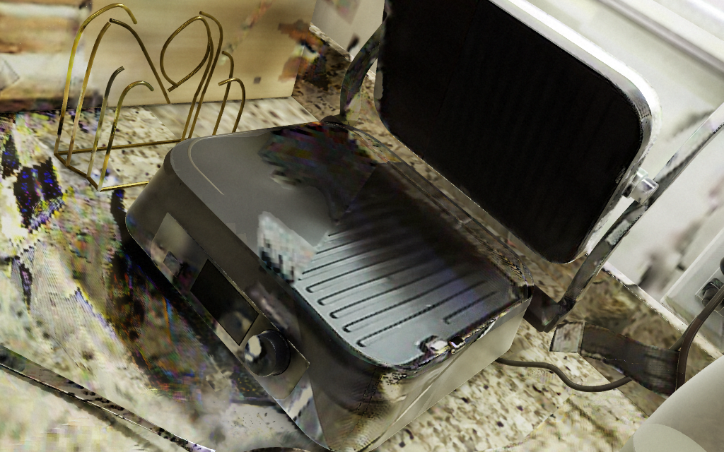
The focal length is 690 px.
depth at the dark curved strip at pixel (x=650, y=378): 60.1 centimeters
the spot at (x=327, y=193) depth (from camera): 62.1 centimeters
the spot at (x=223, y=162) distance from lens: 59.4 centimeters
the spot at (x=664, y=58) vs the spot at (x=245, y=208) farther: The spot at (x=664, y=58)
depth to the spot at (x=476, y=239): 66.7 centimeters
Distance (the spot at (x=407, y=96), the spot at (x=664, y=58)): 24.8 centimeters
measured depth of the wire rack at pixel (x=95, y=15): 59.0 centimeters
the spot at (x=575, y=3) z distance from camera: 70.4 centimeters
